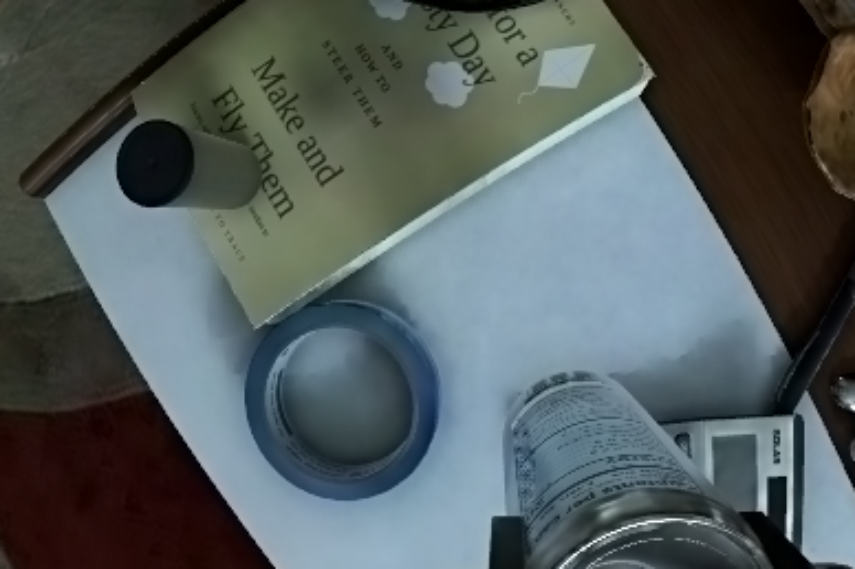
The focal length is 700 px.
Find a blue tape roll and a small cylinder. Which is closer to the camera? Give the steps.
Blue tape roll: at (258, 376), depth ≈ 31.6 cm
Small cylinder: at (172, 170), depth ≈ 21.4 cm
Compare the depths: 21.4 < 31.6
Answer: small cylinder
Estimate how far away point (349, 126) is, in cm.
29.0
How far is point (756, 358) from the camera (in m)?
0.342
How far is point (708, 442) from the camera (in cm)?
33.4
